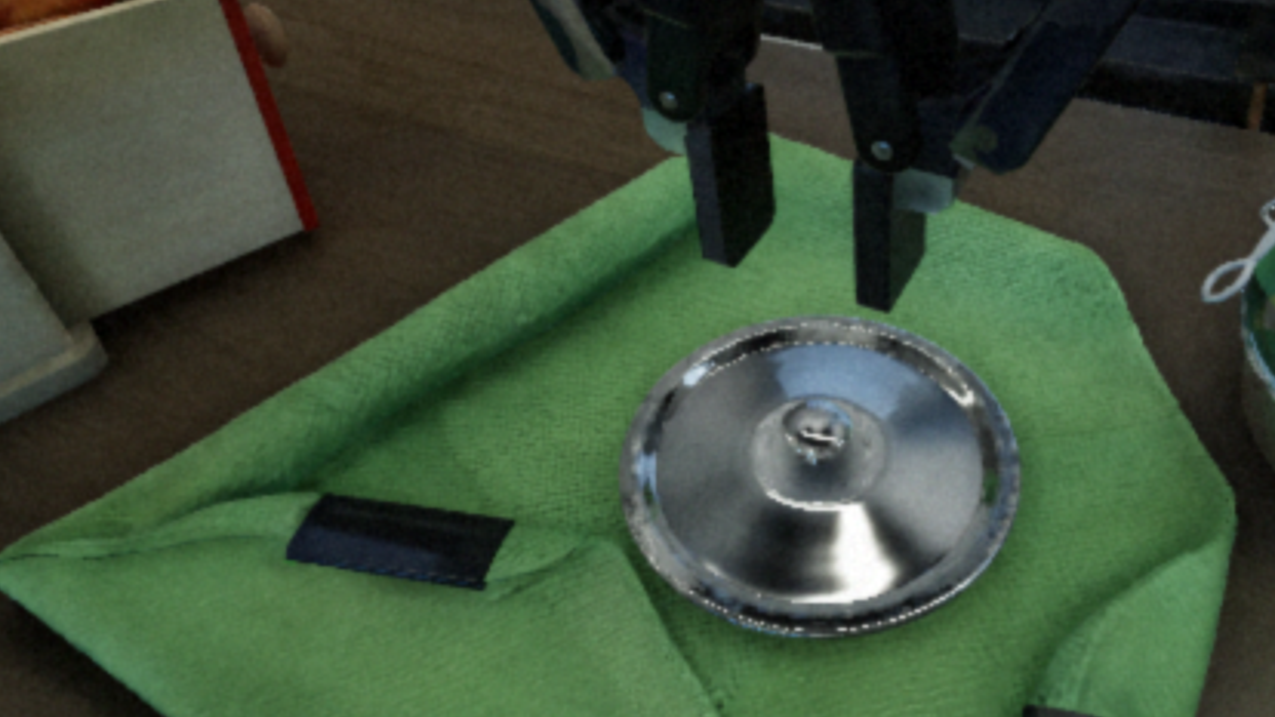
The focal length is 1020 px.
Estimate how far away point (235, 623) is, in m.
0.222
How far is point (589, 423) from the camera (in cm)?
27.1
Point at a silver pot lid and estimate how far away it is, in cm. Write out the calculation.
Position in the image: (759, 447)
Endpoints: (619, 476), (1022, 476)
Span in pixels = 1022 - 619 = 403 px
Actual span ≈ 9.7 cm
Distance from the camera = focal length × actual span / span in pixels = 1020 × 9.7 / 403 = 24.6 cm
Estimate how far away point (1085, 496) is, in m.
0.243
